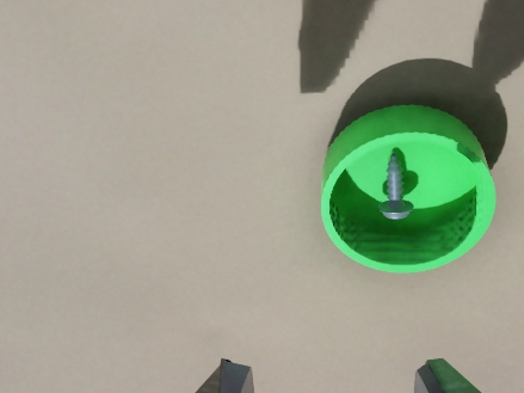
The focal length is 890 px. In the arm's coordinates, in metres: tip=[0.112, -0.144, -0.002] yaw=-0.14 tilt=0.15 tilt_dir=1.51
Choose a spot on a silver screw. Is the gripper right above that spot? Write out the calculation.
Silver screw: pixel (398, 208)
Where the gripper would land: (325, 213)
Offset right in the image ≈ 0.015 m
Offset up in the image ≈ -0.003 m
Image right, in the arm's axes = (cos(yaw), sin(yaw)) = (cos(-0.14), sin(-0.14)) = (0.990, -0.140)
Image up, in the arm's axes = (-sin(yaw), cos(yaw)) = (0.140, 0.990)
Move = offset right · image right + offset up · image up = 0.015 · (0.990, -0.140) + (-0.003) · (0.140, 0.990) = (0.014, -0.005) m
Goal = tip + move = (0.112, -0.144) + (0.014, -0.005) = (0.126, -0.149) m
Distance to move = √(0.014² + (-0.005)²) = 0.015 m
Lined up (within 0.02 m)? 0.015 < 0.02, so yes
